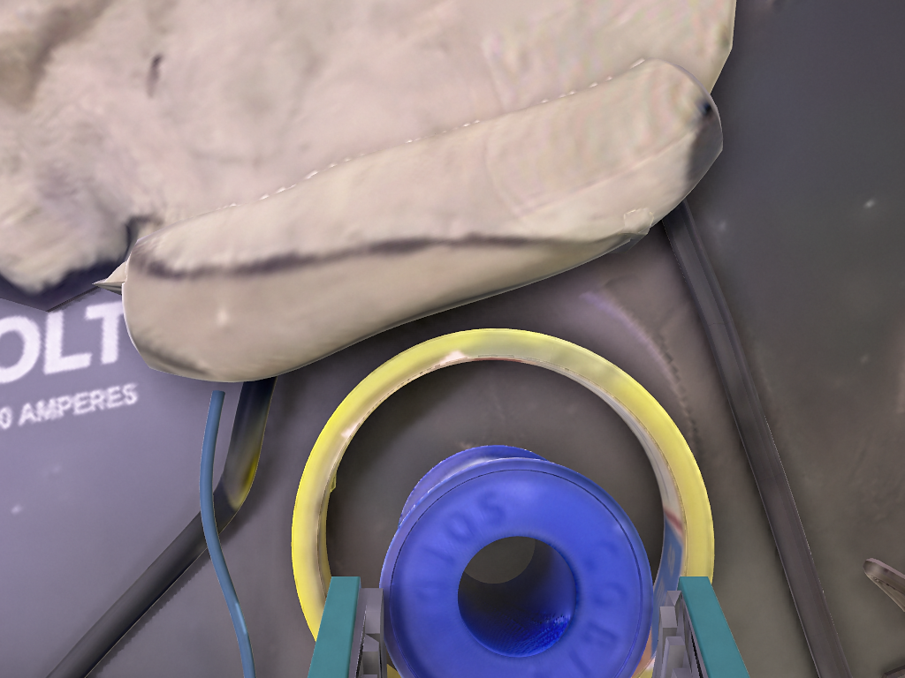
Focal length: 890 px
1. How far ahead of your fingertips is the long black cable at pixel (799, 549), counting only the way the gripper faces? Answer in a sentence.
In the gripper's forward direction, the gap from the tips to the long black cable at pixel (799, 549) measures 5.4 cm.
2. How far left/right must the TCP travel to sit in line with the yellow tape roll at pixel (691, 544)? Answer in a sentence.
To line the gripper up with the yellow tape roll at pixel (691, 544), it needs to move 3.9 cm to the right.
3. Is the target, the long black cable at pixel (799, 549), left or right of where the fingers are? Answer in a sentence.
The side of the gripper that the long black cable at pixel (799, 549) is on is the right.
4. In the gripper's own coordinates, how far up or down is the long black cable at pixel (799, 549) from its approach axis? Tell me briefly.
You'd move 3.4 cm down.
